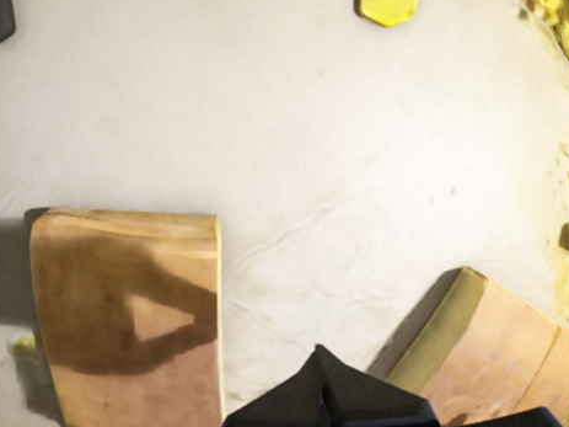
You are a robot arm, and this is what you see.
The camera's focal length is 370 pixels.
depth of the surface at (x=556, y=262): 25.2 cm
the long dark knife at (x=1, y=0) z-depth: 15.3 cm
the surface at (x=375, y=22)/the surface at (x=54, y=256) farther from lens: the surface at (x=375, y=22)
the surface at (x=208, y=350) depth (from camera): 18.0 cm
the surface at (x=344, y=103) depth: 20.7 cm
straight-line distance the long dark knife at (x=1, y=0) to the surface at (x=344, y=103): 23.0 cm
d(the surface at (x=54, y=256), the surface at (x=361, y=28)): 21.9 cm
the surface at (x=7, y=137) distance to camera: 18.5 cm
